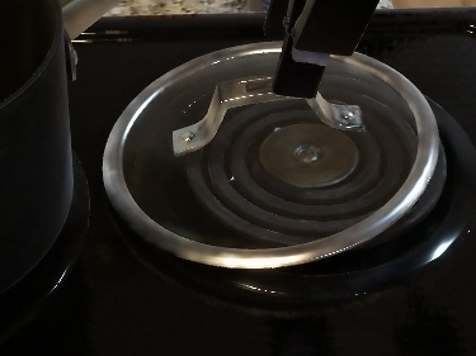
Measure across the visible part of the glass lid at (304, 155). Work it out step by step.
True size ~ 17.6 cm
Endpoints: (104, 155), (437, 155)
Size in pixels = 437 - 104 = 333 px
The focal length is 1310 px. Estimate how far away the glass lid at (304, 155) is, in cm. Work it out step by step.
Distance from the camera = focal length * true size / size in pixels = 1310 * 17.6 / 333 = 69.2 cm
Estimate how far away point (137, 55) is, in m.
0.783
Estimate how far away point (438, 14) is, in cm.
81.4
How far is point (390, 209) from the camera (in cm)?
64.2
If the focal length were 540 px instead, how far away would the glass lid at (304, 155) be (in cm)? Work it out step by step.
Distance from the camera = focal length * true size / size in pixels = 540 * 17.6 / 333 = 28.5 cm
